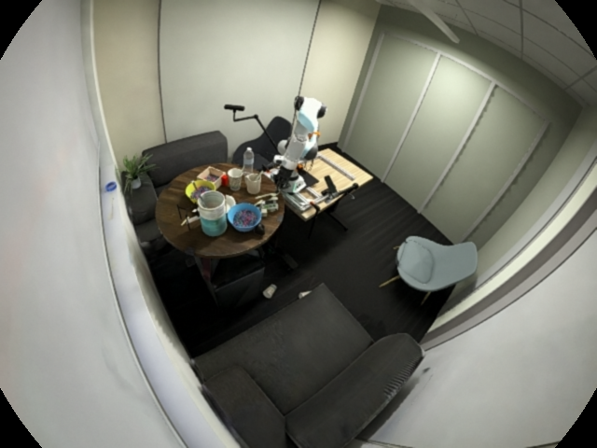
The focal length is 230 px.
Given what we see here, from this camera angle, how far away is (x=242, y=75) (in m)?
2.15

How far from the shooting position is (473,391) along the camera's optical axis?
2.077ft

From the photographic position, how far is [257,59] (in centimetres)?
210.2

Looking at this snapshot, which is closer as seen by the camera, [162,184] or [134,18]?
[134,18]

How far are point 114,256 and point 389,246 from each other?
2.77 metres

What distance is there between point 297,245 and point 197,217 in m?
1.43

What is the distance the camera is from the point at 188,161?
7.286 feet

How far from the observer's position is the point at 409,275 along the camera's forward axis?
2.09 m

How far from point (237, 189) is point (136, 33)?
1.72 metres

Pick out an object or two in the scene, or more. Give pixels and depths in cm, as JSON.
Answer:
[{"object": "pot plant", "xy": [134, 177], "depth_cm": 178.0}, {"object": "blue bowl", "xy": [232, 213], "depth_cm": 120.2}, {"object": "gray chair", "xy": [437, 261], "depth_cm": 226.4}]

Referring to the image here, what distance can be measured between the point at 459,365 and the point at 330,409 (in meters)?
0.76

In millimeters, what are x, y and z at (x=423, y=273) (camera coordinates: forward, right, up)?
(2131, 1272, -500)

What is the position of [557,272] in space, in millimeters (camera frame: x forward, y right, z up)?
(634, 1294, -240)

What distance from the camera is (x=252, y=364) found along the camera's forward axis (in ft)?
4.26

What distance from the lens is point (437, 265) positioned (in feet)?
7.28

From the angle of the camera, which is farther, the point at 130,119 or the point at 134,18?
the point at 130,119

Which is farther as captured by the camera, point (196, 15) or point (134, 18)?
point (196, 15)

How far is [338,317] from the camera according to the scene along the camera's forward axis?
1.64 m
